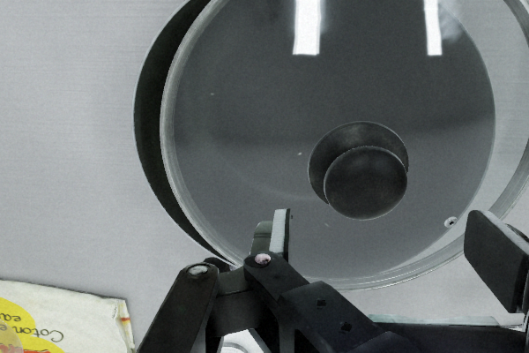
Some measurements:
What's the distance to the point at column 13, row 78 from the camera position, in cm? 36.9 cm
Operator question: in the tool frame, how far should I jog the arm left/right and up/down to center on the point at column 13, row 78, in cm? left 30.9 cm and up 3.7 cm
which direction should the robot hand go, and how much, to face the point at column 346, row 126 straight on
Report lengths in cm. left 0.7 cm and up 2.8 cm
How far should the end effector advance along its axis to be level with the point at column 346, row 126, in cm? 5.9 cm
